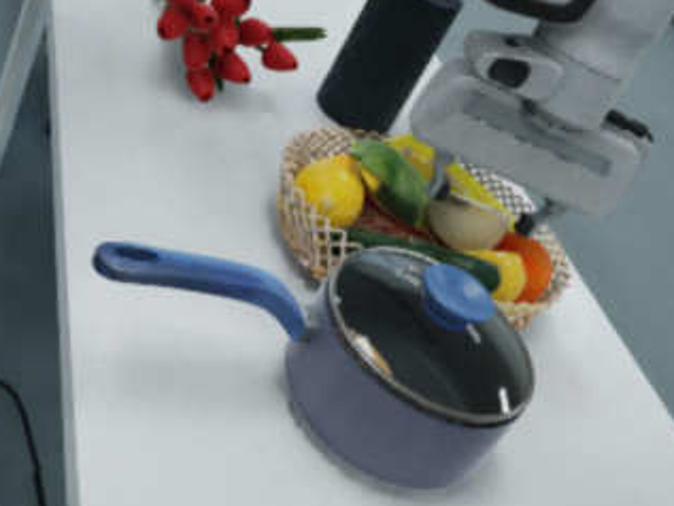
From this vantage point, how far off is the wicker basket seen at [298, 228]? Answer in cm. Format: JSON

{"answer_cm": 81.8}

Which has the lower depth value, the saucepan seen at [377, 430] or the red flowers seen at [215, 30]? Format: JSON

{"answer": "saucepan"}

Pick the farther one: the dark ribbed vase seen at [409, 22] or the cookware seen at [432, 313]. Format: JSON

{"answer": "dark ribbed vase"}

